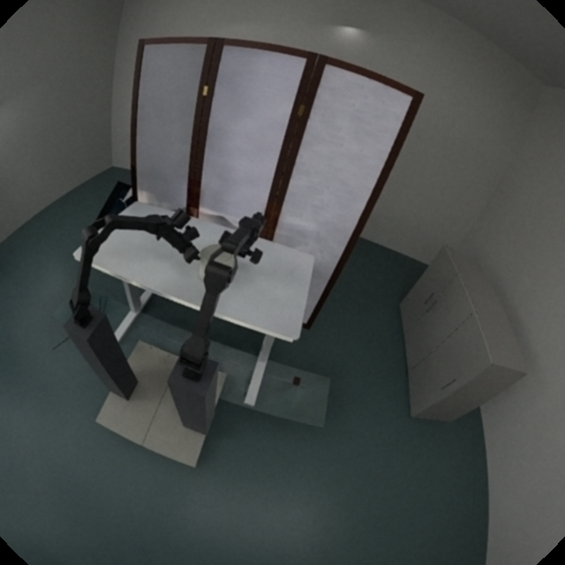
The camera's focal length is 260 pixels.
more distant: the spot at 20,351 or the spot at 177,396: the spot at 20,351
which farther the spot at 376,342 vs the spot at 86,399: the spot at 376,342
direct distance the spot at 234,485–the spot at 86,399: 102.3cm
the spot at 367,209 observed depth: 128.4cm
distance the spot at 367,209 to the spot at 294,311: 65.8cm
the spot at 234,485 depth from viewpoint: 112.4cm
